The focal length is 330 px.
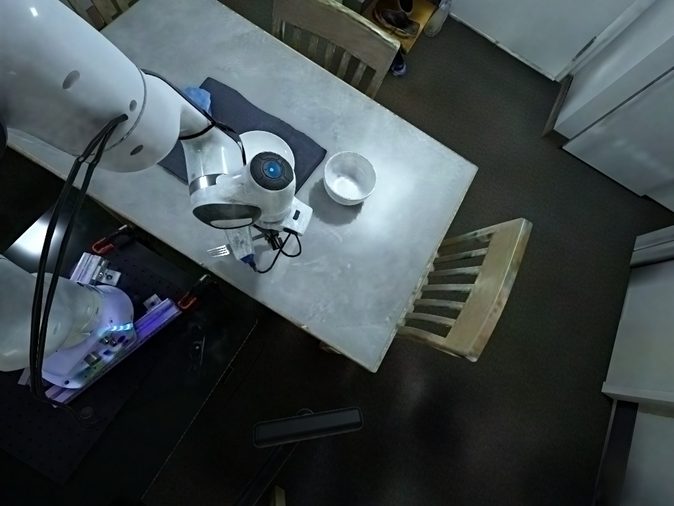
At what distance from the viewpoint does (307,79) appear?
1071 millimetres

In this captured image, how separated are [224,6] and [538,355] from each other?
2.134 m

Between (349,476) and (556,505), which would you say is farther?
(556,505)

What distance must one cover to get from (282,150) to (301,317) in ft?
1.603

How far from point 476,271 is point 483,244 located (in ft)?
3.403

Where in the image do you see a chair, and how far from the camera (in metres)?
(374, 49), 1.047 metres

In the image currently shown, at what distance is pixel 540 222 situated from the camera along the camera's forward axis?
2.022 metres

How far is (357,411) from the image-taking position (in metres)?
0.537

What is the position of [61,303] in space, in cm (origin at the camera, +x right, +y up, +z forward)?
(-37.2, -6.8, 44.0)

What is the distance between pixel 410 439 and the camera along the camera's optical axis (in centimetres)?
154.1

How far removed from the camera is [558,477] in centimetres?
161.8

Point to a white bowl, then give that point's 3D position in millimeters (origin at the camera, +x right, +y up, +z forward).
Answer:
(345,182), at (27, 212, 985)

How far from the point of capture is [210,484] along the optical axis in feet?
4.431

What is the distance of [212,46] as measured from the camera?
1039mm

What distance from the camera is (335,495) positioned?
4.666 feet

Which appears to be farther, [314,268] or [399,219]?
[399,219]

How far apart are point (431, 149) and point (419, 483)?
1.461 metres

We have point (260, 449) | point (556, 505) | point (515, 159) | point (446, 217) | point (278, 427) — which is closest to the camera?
point (278, 427)

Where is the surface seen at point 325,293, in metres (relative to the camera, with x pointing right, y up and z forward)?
(-0.031, -0.110, 0.888)
